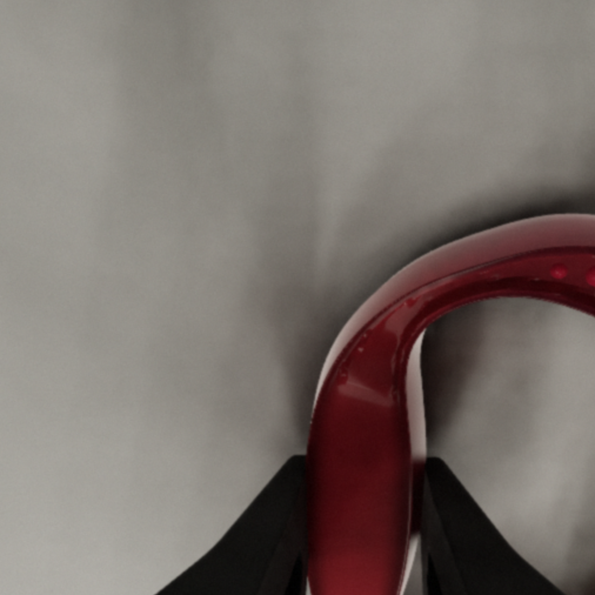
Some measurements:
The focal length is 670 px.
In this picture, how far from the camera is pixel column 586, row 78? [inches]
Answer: 3 inches.
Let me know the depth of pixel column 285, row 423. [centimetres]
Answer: 12 centimetres.
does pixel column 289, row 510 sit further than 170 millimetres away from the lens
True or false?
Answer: False.
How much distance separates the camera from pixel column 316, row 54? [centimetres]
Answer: 9 centimetres.
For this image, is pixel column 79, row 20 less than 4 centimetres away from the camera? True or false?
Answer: False.
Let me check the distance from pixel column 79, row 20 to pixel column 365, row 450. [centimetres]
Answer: 7 centimetres.
